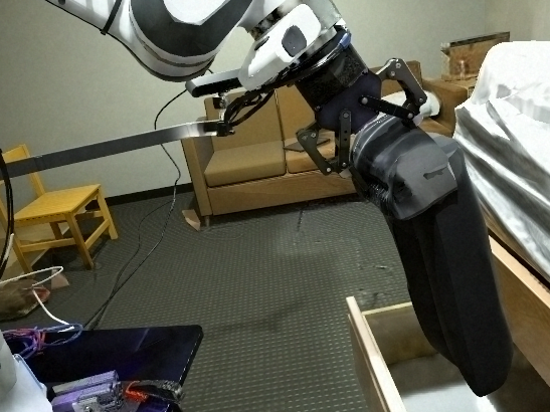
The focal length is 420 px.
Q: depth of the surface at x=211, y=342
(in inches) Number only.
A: 76.7
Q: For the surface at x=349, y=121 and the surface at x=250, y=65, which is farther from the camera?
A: surface at x=349, y=121
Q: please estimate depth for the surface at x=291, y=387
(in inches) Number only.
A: 63.9
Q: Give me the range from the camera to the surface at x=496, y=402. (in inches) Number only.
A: 31.0
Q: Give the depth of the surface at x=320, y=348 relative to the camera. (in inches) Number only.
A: 70.2
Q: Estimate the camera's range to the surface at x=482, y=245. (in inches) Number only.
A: 17.4
